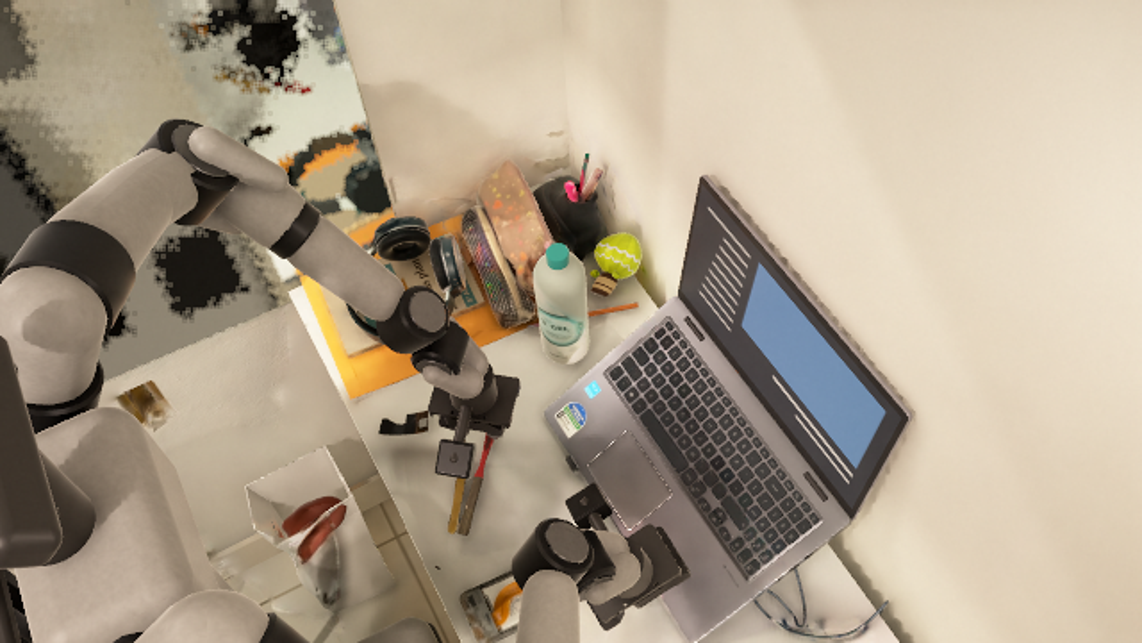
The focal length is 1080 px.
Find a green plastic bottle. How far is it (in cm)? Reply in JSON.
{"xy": [554, 292], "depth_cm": 133.6}
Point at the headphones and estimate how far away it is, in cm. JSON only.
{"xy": [413, 234], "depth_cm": 150.1}
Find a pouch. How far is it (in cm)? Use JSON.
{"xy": [525, 236], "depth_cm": 149.4}
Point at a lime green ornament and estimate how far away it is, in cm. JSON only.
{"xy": [611, 259], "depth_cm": 151.9}
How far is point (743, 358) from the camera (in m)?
1.289
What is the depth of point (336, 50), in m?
1.303
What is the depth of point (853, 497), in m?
1.182
